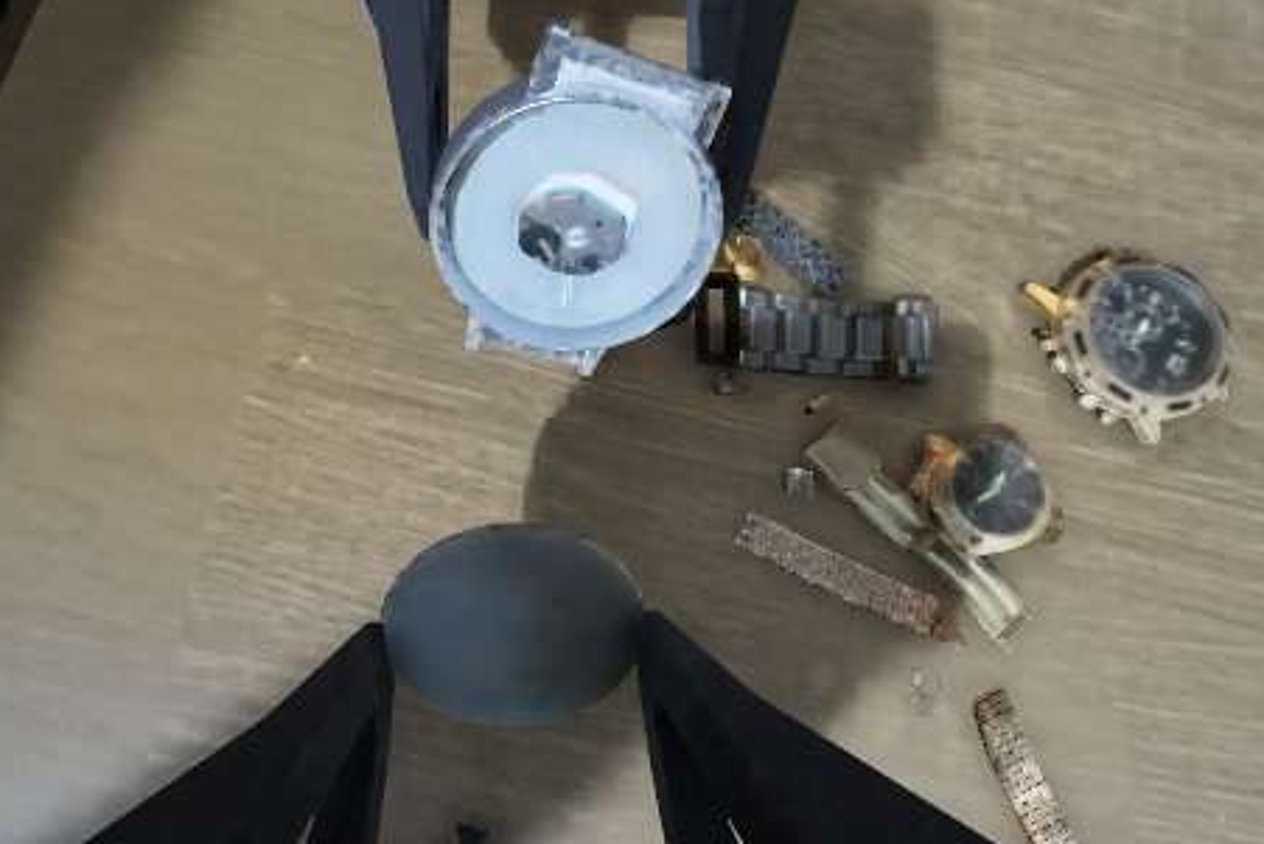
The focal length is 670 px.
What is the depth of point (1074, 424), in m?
0.190
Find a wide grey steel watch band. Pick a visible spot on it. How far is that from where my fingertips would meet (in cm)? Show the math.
Where the fingertips would meet: pixel (514, 646), depth ≈ 11.7 cm
Wide grey steel watch band: pixel (822, 349), depth ≈ 18.8 cm
Forward = object depth - fingertip depth = 18.8 - 11.7 = 7.1 cm
Right of the fingertips ≈ 8.2 cm
Down from the fingertips ≈ -6.8 cm
Total distance = √(forward² + right² + down²) = √(7.1² + 8.2² + (-6.8)²) = 12.8 cm
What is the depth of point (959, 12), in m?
0.215
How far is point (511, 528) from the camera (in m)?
0.102
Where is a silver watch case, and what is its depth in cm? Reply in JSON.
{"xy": [587, 68], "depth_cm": 9.0}
